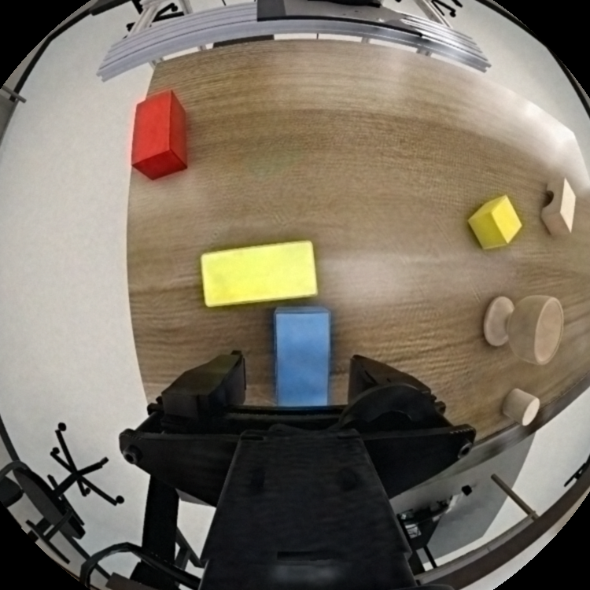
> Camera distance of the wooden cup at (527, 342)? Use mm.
Approximately 108 millimeters.
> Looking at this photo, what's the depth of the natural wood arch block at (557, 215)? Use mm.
Approximately 134 millimeters.
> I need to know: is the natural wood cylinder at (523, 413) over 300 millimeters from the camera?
No.
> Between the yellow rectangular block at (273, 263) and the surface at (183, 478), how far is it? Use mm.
Approximately 104 millimeters.
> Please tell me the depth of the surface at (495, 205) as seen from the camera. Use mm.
Approximately 128 millimeters.
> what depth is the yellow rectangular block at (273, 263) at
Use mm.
Approximately 127 millimeters.
